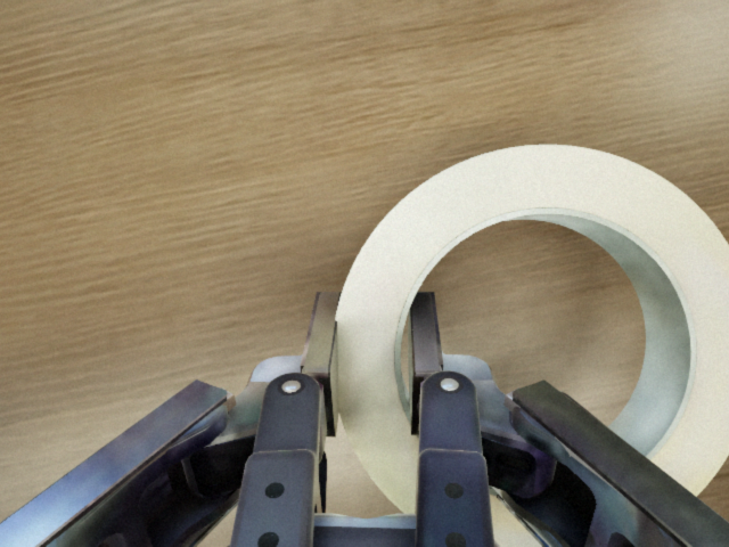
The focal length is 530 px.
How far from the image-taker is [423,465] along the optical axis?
92 millimetres

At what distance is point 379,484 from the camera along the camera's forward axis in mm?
143

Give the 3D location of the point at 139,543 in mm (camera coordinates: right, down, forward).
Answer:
(-42, 50, 101)

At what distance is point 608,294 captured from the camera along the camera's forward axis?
21.1cm

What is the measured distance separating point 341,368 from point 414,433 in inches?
0.99

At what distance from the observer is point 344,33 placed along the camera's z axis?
213 mm

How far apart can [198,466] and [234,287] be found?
114 mm

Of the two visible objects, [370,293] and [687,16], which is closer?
[370,293]

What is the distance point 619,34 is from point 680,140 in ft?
0.160

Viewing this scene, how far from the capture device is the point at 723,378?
138mm

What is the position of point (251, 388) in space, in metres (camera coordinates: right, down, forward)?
(-0.026, 0.026, 0.123)

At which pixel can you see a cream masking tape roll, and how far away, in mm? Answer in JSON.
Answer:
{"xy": [691, 408], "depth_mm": 139}

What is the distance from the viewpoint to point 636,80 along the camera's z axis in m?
0.208

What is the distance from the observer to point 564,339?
21.2cm

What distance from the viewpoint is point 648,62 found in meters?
0.208

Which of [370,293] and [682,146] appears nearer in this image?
[370,293]

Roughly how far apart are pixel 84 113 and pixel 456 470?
0.670 feet
